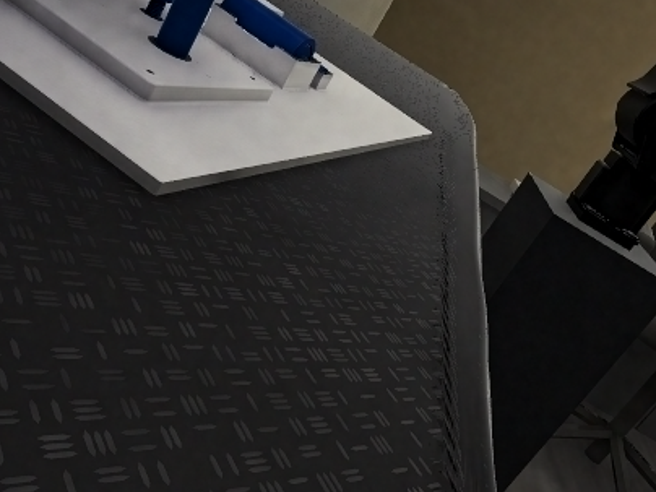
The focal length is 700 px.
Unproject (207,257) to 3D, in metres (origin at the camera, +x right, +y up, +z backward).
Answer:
(-0.037, -0.004, -0.219)

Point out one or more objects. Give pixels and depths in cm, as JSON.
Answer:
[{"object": "blue thick cylinder", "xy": [252, 20], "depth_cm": 43.3}]

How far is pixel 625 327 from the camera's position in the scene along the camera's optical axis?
0.645 meters

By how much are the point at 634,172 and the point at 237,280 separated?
529 mm

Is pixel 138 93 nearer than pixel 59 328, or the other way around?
pixel 59 328

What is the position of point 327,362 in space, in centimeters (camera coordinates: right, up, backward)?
(0.0, -3.4, -20.4)

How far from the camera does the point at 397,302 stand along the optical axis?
265 millimetres

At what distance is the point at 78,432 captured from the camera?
0.448 feet

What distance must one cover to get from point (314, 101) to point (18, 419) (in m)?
0.343

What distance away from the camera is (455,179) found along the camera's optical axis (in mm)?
535

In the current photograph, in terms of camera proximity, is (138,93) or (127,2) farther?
(127,2)

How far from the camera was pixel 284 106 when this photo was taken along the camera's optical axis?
39.9 cm

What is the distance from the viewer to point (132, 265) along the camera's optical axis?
0.637 ft

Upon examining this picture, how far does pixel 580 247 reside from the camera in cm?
62.1

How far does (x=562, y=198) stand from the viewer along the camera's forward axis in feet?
2.329

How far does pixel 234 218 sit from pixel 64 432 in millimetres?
128

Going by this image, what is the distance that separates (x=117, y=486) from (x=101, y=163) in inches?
5.21

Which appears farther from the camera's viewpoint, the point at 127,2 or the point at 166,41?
the point at 127,2
